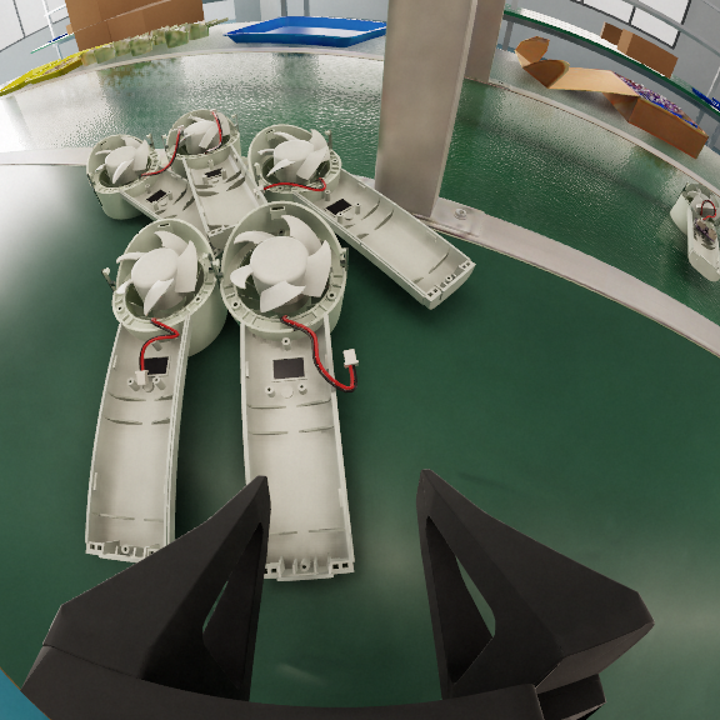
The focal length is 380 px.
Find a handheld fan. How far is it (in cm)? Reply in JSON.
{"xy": [301, 304], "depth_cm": 19.7}
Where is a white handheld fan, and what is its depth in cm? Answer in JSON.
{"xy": [706, 265], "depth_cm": 22.6}
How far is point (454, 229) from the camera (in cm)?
25.9
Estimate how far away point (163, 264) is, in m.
0.17
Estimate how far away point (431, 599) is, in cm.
8.8
